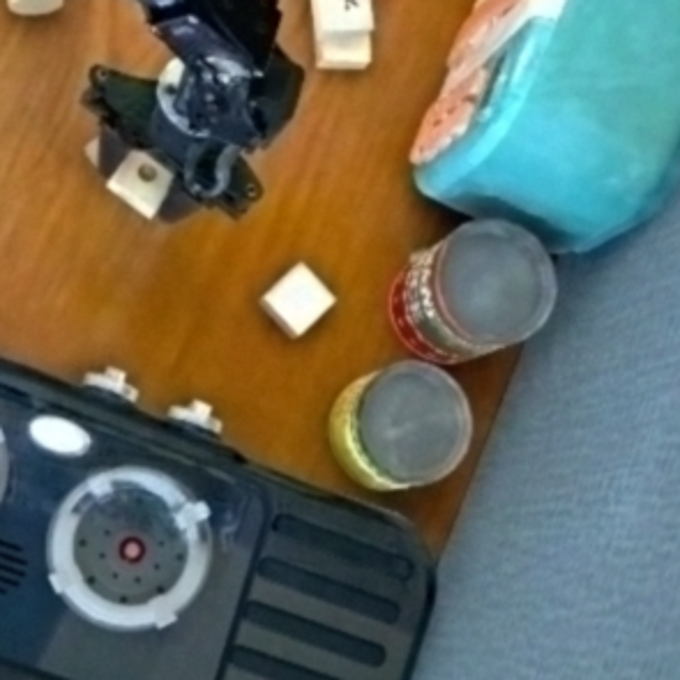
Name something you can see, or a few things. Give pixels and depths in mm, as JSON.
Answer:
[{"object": "white rectangular block", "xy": [335, 12], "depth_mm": 836}, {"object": "white square block", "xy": [298, 310], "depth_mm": 820}, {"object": "yellow pineapple can", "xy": [416, 404], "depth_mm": 797}]

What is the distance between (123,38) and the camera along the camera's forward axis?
2.729ft

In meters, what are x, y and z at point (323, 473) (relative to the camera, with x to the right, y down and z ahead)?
(-0.009, 0.075, 0.827)

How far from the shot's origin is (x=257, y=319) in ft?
2.721

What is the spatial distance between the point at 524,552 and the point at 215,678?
0.172m

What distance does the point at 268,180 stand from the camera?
84.3cm

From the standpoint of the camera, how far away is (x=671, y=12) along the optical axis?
0.752m

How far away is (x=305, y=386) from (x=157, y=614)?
6.37 inches

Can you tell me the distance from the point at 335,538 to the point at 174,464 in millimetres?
94

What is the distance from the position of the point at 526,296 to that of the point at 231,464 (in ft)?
0.601

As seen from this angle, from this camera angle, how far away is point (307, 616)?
770 mm

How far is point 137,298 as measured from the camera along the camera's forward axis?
2.667 feet

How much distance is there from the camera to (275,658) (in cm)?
76.2

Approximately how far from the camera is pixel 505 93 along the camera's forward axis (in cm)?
73.1

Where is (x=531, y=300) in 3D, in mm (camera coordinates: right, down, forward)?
(103, -21, 801)
